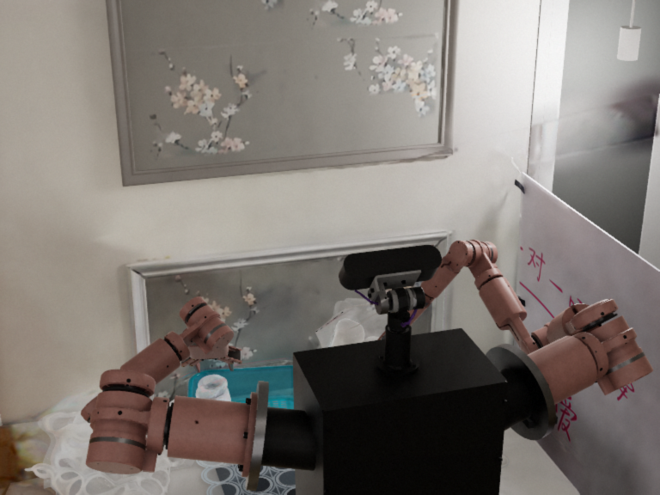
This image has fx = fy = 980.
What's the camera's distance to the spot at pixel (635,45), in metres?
roughly 2.12 meters
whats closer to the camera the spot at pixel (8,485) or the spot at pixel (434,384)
the spot at pixel (434,384)
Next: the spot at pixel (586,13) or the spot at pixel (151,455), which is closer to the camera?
the spot at pixel (151,455)
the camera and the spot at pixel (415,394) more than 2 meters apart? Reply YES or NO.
NO
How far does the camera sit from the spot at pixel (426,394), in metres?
roughly 1.45 meters
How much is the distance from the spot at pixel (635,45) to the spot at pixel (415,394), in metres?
roughly 1.08 meters
